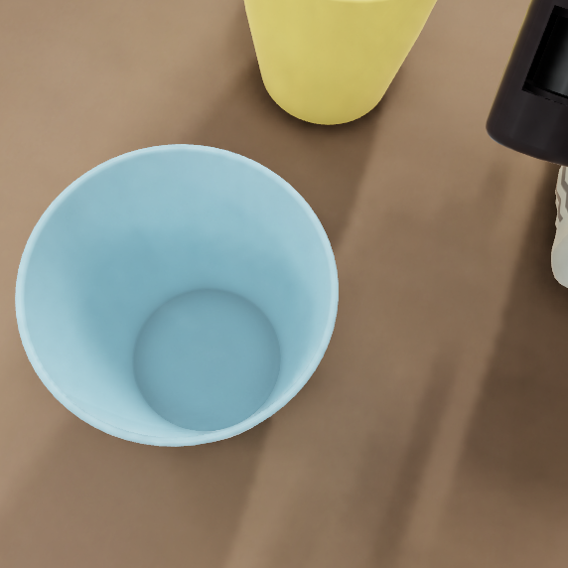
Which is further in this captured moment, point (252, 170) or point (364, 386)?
point (364, 386)

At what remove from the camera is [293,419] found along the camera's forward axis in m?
0.23

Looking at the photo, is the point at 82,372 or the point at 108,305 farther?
the point at 108,305

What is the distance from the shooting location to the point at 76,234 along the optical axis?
176 mm

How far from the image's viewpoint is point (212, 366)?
0.772 ft

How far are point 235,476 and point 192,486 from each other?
0.01 m

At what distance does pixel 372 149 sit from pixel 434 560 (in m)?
0.15

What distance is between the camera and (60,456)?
0.749ft

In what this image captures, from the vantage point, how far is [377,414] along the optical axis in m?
0.23

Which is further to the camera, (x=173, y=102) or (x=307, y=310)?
(x=173, y=102)

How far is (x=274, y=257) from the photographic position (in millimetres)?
202

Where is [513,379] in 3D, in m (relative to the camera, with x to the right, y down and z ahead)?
(0.082, 0.034, 0.240)

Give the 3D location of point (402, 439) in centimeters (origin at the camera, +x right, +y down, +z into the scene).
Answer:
(4.1, 5.4, 23.3)

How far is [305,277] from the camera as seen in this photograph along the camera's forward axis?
186mm

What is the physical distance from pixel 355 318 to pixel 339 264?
21 mm

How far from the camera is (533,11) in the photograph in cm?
8.8
